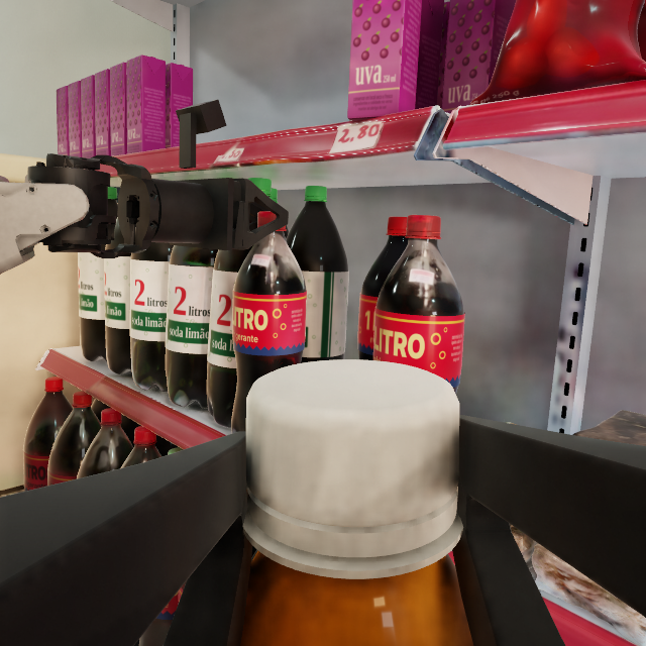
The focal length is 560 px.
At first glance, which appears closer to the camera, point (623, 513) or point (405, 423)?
point (623, 513)

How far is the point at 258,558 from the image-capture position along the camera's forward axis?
0.08 meters

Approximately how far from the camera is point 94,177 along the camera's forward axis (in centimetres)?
44.2

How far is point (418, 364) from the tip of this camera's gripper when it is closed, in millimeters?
400

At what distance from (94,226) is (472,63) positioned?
0.35 metres

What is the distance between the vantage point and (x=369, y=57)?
1.502 feet

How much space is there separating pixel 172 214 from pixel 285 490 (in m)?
0.46

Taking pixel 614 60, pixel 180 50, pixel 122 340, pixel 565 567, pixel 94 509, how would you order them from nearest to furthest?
pixel 94 509
pixel 614 60
pixel 565 567
pixel 122 340
pixel 180 50

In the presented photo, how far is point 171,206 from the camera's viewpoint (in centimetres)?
49.4

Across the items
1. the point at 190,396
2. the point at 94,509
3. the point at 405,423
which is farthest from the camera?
the point at 190,396

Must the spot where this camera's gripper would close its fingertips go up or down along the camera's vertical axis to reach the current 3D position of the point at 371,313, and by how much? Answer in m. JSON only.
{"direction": "up", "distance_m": 0.033}

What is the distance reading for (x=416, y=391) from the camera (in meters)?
0.07

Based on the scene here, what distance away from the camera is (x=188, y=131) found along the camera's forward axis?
0.52 m

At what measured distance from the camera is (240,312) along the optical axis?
596mm

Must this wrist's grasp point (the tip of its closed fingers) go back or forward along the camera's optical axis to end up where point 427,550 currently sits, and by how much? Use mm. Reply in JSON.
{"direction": "back", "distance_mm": 20}

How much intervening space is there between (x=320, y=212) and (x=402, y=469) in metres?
0.70

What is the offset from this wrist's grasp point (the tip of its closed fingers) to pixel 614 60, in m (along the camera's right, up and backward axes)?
(0.169, 0.179, -0.243)

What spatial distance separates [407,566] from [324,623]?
0.01m

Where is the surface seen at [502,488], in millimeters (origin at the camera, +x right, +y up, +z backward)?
(20, -18, -62)

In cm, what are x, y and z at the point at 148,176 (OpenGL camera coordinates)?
(-15.0, 12.7, -48.6)

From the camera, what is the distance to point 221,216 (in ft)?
1.69

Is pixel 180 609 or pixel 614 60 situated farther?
pixel 614 60

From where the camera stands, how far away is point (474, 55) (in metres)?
0.49

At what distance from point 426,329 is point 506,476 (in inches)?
16.65

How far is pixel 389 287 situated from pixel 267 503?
1.426 ft

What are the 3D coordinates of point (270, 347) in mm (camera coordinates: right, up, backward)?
(-56, -26, -591)

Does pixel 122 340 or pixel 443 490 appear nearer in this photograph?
pixel 443 490
